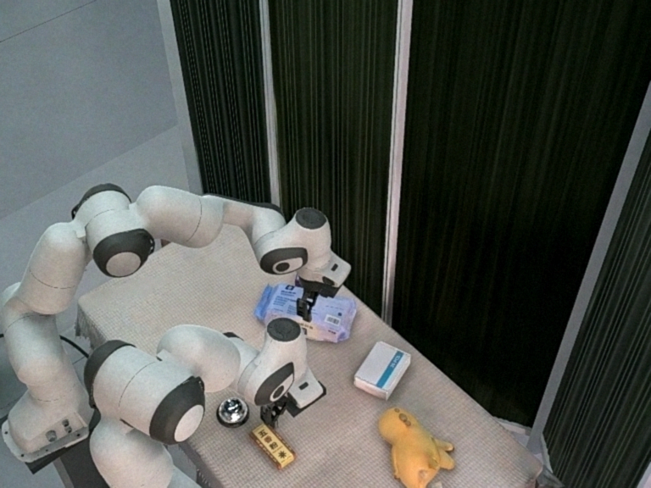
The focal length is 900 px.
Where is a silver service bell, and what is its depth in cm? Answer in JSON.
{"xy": [236, 415], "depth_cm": 217.9}
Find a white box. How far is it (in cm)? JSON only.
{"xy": [381, 378], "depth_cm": 223.0}
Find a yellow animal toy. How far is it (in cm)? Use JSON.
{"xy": [413, 460], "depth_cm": 203.3}
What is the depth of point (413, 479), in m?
2.037
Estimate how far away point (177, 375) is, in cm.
144.9
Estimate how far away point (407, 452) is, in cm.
204.3
